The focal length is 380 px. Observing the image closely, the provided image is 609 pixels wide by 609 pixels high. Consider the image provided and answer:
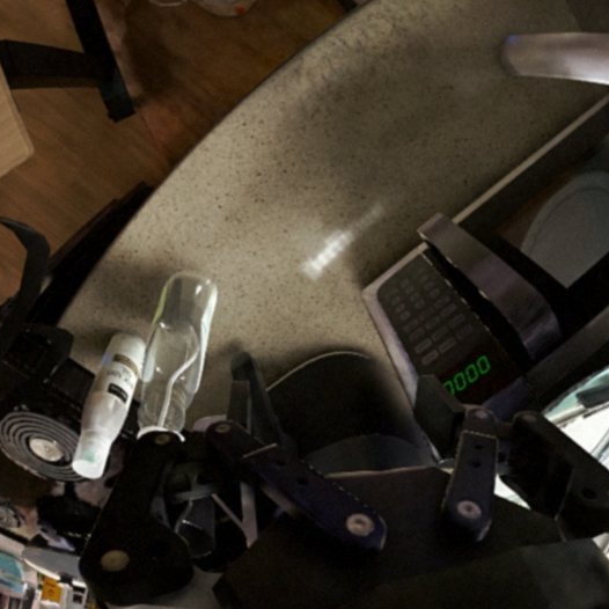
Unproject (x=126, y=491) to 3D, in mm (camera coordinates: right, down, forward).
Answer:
(-43, 44, 76)

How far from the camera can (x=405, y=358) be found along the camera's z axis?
33.4cm

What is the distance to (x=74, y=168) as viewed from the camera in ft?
3.596

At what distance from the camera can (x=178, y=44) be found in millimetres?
957

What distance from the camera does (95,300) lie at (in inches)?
17.56

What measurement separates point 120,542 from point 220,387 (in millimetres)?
503

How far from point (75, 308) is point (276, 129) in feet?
1.125

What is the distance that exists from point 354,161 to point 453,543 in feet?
1.316

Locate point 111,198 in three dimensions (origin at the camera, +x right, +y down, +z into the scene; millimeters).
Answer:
(-667, -390, 1180)

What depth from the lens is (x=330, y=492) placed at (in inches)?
2.96

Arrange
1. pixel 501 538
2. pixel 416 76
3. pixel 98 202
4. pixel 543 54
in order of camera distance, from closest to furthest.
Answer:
pixel 501 538, pixel 543 54, pixel 416 76, pixel 98 202

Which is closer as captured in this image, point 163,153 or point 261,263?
point 261,263

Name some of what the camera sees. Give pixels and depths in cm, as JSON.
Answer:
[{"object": "clear spray bottle", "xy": [178, 302], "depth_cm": 36.4}]

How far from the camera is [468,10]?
0.316 metres

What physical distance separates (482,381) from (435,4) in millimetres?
396

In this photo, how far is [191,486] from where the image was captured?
0.103m

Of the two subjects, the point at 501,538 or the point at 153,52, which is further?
the point at 153,52

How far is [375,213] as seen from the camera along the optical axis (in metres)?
0.440
